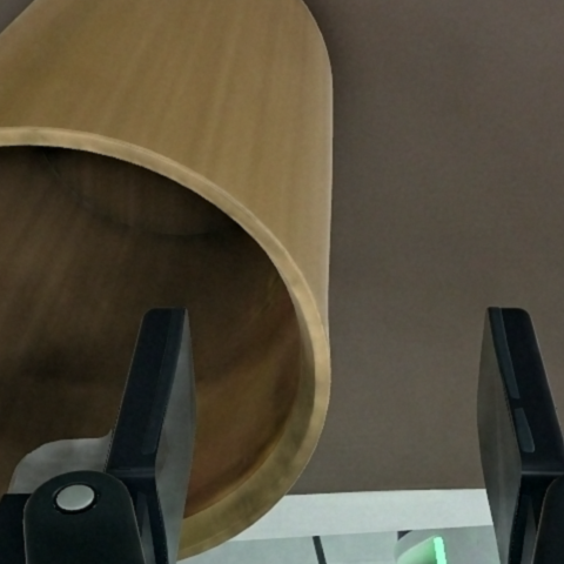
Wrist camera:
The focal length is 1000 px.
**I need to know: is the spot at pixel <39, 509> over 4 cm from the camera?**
Yes.

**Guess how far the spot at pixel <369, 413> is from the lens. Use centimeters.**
Depth: 31.9 cm.

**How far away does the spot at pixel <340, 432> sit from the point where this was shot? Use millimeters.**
It's 323 mm away.

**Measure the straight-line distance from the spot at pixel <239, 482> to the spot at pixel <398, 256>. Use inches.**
It's about 5.3 in.

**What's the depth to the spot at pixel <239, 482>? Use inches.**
I'd estimate 6.6 in.

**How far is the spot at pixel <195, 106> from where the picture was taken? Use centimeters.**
15.0 cm, roughly.

